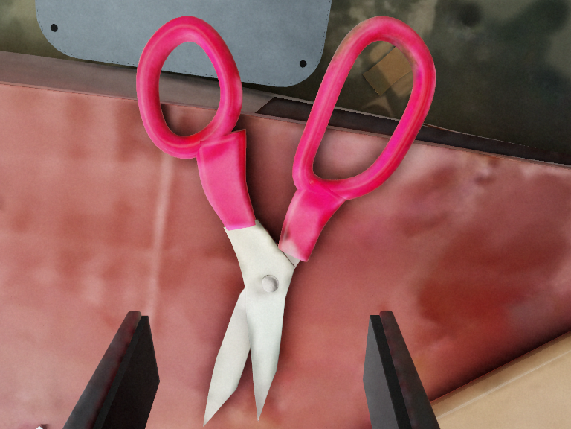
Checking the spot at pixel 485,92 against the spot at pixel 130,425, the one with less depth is the spot at pixel 130,425.
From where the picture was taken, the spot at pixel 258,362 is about 8.3 inches away.
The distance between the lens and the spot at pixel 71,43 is 30.6 inches.
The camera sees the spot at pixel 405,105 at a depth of 45.5 inches.
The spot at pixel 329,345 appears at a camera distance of 8.5 inches.
